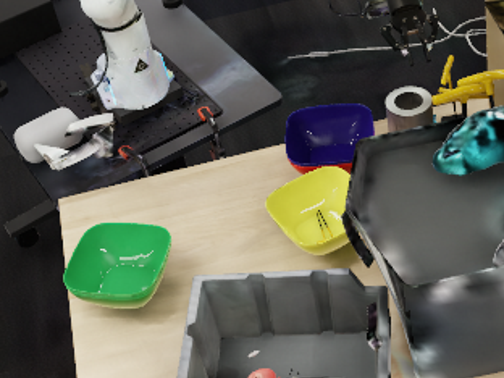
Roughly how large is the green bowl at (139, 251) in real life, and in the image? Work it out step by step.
True span ≈ 19.2 cm
Edges: (69, 260), (164, 260)
Span in pixels = 164 − 69 = 95 px
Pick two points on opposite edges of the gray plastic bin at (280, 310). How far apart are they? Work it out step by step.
True span ≈ 37.0 cm
Edges: (179, 358), (390, 353)
Span in pixels = √((390 − 179)² + (358 − 353)²) = 211 px
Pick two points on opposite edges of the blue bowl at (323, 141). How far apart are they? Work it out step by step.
True span ≈ 20.0 cm
Edges: (284, 139), (374, 131)
Span in pixels = √((374 − 284)² + (139 − 131)²) = 90 px
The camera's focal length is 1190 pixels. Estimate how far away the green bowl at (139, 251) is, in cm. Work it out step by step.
Depth = focal length × true span ÷ span in pixels = 1190 × 19.2 ÷ 95 = 240.5 cm
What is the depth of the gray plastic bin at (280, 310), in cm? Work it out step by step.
Depth = focal length × true span ÷ span in pixels = 1190 × 37.0 ÷ 211 = 208.7 cm
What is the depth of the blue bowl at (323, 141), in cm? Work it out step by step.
Depth = focal length × true span ÷ span in pixels = 1190 × 20.0 ÷ 90 = 264.4 cm
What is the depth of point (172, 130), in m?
2.851
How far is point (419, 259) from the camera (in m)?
2.083
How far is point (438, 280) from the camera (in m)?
1.994
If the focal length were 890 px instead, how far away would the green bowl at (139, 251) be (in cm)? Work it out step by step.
Depth = focal length × true span ÷ span in pixels = 890 × 19.2 ÷ 95 = 179.9 cm
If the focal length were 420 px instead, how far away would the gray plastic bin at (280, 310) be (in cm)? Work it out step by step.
Depth = focal length × true span ÷ span in pixels = 420 × 37.0 ÷ 211 = 73.6 cm
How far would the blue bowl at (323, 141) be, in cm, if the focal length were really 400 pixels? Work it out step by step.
Depth = focal length × true span ÷ span in pixels = 400 × 20.0 ÷ 90 = 88.9 cm
